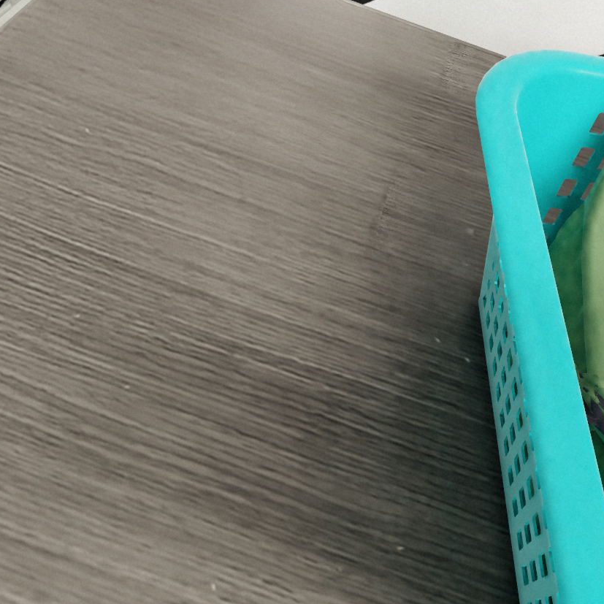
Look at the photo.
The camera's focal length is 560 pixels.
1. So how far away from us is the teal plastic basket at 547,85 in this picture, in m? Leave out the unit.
0.189
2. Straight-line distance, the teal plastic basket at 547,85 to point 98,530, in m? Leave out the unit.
0.214
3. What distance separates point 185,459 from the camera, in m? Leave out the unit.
0.207
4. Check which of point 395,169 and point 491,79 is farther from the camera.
point 395,169
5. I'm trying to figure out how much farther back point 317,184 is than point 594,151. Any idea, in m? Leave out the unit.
0.073
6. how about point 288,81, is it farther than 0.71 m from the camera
no
